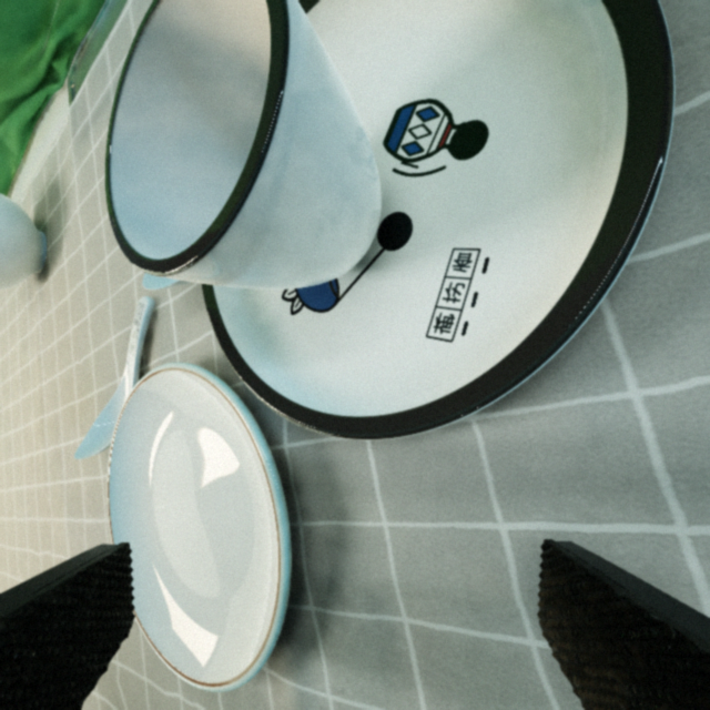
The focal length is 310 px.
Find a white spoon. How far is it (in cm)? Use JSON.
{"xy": [97, 438], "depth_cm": 24.7}
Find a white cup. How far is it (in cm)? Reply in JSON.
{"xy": [240, 144], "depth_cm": 11.9}
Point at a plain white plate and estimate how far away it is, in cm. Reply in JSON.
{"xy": [176, 436], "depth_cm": 21.1}
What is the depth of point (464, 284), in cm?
11.4
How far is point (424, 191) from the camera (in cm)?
12.2
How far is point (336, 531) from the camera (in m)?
0.15
